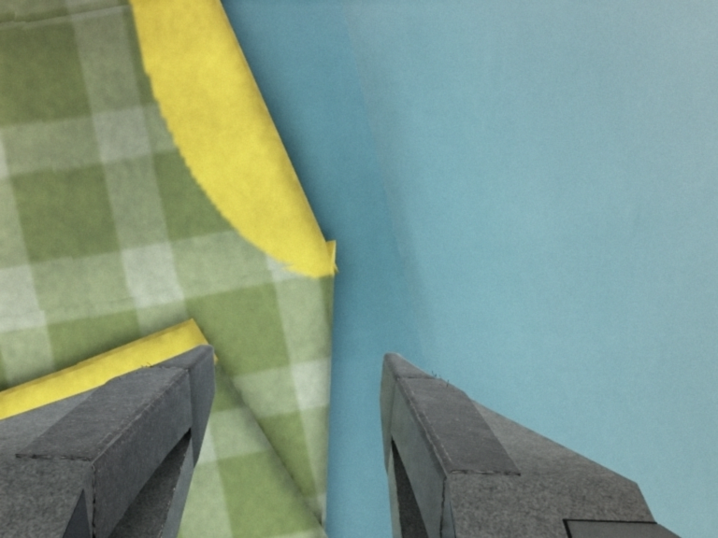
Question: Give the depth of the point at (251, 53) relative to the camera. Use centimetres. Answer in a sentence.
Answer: Seen from the camera, the point at (251, 53) lies at a depth of 20.8 cm.

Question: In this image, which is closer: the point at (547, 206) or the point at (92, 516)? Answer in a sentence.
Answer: Measured from the camera, the closer of the point at (547, 206) and the point at (92, 516) is the point at (92, 516).

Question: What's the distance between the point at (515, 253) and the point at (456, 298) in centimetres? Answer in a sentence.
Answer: The vector from the point at (515, 253) to the point at (456, 298) has a length of 2.3 cm.

